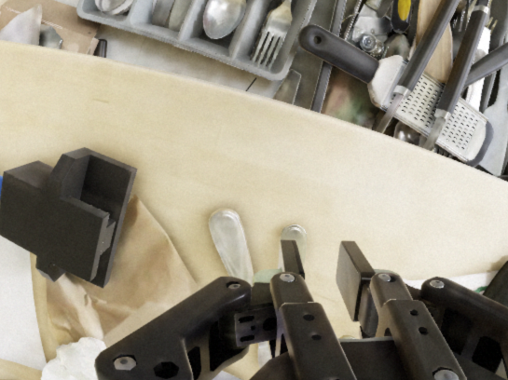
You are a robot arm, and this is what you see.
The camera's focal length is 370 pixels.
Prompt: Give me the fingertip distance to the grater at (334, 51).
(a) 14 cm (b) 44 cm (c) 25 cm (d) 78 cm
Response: c

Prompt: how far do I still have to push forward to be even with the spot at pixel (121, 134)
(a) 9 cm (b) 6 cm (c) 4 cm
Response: a

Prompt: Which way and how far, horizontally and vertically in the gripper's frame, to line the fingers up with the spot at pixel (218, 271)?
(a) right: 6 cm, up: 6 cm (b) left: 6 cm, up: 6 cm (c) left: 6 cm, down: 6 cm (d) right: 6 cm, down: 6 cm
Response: c

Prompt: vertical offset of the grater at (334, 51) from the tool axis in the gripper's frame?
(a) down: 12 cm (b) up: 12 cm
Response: b

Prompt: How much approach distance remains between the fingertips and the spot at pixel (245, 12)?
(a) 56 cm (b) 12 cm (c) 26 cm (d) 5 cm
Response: c

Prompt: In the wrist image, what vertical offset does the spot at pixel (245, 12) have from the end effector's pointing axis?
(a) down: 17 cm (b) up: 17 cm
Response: b

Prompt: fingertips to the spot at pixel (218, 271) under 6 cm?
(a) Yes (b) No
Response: b

